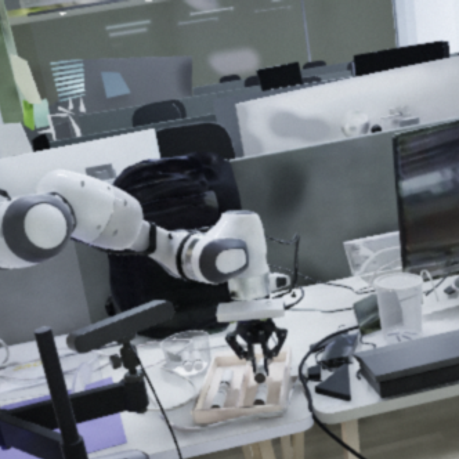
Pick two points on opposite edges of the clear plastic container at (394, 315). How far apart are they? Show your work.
Actual size ~ 9.1 cm
Edge pixels: (380, 316), (421, 314)
Size in the image = sqrt((421 - 380)**2 + (316 - 314)**2) = 41 px
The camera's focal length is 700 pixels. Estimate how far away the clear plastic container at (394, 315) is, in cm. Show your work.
Depth = focal length * actual size / size in the image = 700 * 9.1 / 41 = 155.4 cm
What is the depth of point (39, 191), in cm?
113.8
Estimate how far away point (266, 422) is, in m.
1.343
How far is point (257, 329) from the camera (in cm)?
145.7
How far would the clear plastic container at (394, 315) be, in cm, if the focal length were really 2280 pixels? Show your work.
Depth = focal length * actual size / size in the image = 2280 * 9.1 / 41 = 506.0 cm
